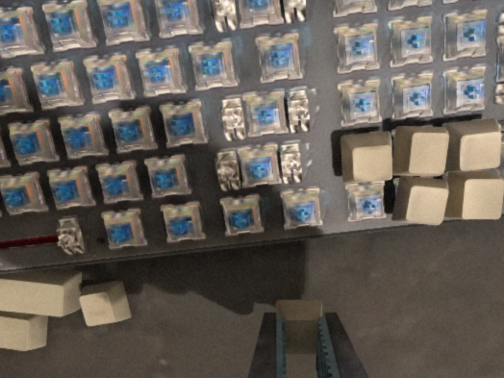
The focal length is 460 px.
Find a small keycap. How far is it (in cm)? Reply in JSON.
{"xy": [432, 151], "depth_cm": 16.2}
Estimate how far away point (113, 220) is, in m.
0.18
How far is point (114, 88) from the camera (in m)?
0.17
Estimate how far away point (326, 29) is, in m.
0.17
